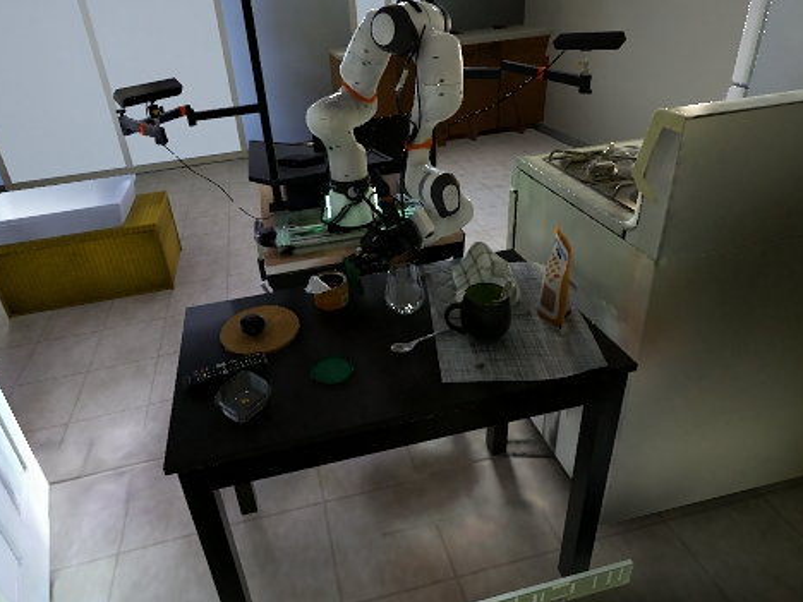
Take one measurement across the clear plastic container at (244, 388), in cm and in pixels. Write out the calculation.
Actual size ≈ 9.5 cm
Edges: (224, 414), (261, 377)
Apparent size = √((261 - 224)² + (414 - 377)²) = 52 px
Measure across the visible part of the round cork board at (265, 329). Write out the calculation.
Actual size ≈ 18.2 cm
Edges: (219, 333), (298, 327)
Apparent size = √((298 - 219)² + (333 - 327)²) = 79 px
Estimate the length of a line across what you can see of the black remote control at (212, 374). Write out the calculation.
Actual size ≈ 17.0 cm
Edges: (183, 384), (265, 358)
Apparent size = √((265 - 183)² + (384 - 358)²) = 86 px
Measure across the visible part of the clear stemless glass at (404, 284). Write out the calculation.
Actual size ≈ 12.0 cm
Edges: (404, 262), (404, 313)
Apparent size = 313 - 262 = 51 px
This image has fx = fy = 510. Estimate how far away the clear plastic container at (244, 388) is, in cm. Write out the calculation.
Distance from the camera = focal length × actual size / apparent size = 510 × 9.5 / 52 = 93.2 cm
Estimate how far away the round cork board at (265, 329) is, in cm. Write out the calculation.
Distance from the camera = focal length × actual size / apparent size = 510 × 18.2 / 79 = 117.5 cm
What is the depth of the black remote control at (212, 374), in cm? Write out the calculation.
Distance from the camera = focal length × actual size / apparent size = 510 × 17.0 / 86 = 100.8 cm
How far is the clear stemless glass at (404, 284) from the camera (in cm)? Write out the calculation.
Distance from the camera = focal length × actual size / apparent size = 510 × 12.0 / 51 = 120.0 cm
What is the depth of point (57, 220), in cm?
258.5
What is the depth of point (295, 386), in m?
1.023
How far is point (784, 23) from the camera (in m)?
1.526
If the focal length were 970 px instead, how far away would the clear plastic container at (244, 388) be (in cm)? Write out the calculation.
Distance from the camera = focal length × actual size / apparent size = 970 × 9.5 / 52 = 177.2 cm
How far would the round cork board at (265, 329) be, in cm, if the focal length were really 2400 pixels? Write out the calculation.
Distance from the camera = focal length × actual size / apparent size = 2400 × 18.2 / 79 = 552.9 cm
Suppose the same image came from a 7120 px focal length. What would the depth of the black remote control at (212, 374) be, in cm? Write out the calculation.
Distance from the camera = focal length × actual size / apparent size = 7120 × 17.0 / 86 = 1407.4 cm
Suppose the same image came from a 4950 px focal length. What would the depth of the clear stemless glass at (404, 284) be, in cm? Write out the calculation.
Distance from the camera = focal length × actual size / apparent size = 4950 × 12.0 / 51 = 1164.7 cm
